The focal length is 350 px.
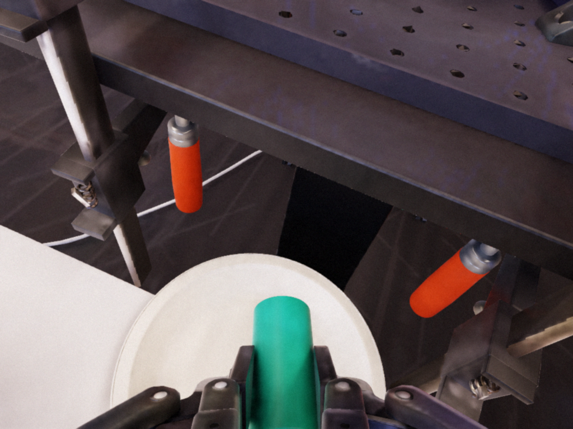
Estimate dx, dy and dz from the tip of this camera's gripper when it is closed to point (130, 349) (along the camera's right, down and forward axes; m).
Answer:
(-0.084, 0.005, 0.031)

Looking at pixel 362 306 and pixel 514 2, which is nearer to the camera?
pixel 514 2

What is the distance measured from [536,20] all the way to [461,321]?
1.082m

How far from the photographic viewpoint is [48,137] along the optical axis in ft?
4.227

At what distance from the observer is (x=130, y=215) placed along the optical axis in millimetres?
209

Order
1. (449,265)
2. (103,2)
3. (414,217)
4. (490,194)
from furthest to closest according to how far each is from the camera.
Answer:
1. (414,217)
2. (449,265)
3. (103,2)
4. (490,194)

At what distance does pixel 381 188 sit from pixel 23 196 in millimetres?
1325

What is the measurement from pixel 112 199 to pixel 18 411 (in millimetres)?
122

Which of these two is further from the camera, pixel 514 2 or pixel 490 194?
pixel 514 2

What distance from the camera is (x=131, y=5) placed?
0.164 metres

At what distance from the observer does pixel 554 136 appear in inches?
5.21

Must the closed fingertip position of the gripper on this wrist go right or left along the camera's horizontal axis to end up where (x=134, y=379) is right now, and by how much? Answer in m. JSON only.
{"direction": "left", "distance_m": 0.079}

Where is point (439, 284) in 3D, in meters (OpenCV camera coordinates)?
(0.103, 0.047, 0.238)

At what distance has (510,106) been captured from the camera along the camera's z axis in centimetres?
13.2

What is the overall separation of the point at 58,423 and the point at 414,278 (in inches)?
44.08

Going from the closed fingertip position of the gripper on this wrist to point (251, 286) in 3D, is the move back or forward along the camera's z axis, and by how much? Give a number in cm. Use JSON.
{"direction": "forward", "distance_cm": 7.6}

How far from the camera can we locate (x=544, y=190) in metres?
0.125

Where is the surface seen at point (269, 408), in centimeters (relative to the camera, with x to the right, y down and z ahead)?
(-0.6, 7.4, 13.4)

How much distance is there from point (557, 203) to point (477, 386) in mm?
76

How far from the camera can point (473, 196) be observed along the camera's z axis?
11.8cm

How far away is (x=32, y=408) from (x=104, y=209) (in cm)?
11.2

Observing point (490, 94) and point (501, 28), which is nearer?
point (490, 94)

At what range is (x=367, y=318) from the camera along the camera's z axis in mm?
1050

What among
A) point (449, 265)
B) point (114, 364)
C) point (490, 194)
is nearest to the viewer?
point (490, 194)

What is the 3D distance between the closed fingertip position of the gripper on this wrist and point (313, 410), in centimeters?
2.8

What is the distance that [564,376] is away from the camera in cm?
103.1

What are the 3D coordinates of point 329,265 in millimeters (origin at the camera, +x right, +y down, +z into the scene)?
(40, 46, 322)
